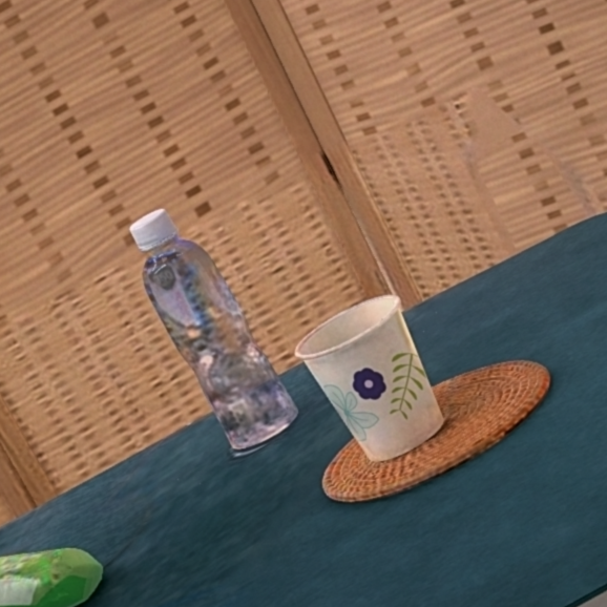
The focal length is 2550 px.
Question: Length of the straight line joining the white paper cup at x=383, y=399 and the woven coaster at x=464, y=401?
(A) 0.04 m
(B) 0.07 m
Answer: B

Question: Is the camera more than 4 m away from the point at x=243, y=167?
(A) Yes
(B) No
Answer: B

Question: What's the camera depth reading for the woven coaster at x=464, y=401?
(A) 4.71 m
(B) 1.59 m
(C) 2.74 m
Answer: B

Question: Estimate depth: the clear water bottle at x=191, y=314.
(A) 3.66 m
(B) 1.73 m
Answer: B

